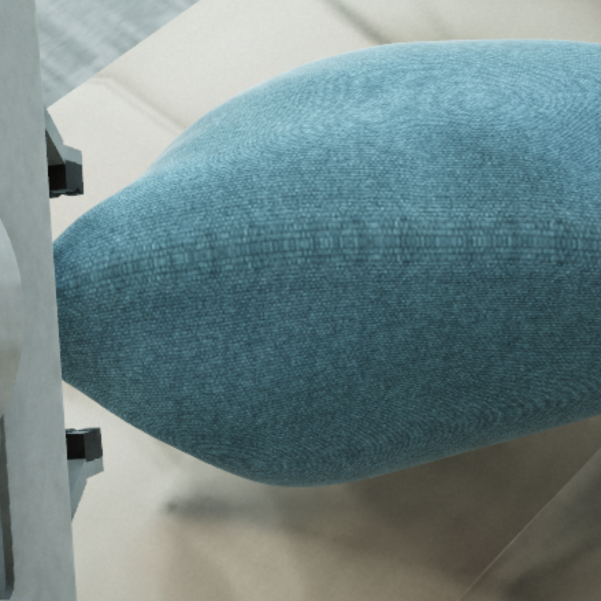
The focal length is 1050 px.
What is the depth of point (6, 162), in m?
0.28
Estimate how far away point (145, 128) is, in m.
0.87
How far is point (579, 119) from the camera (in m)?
0.41
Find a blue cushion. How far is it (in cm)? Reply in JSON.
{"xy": [405, 175], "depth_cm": 37.7}
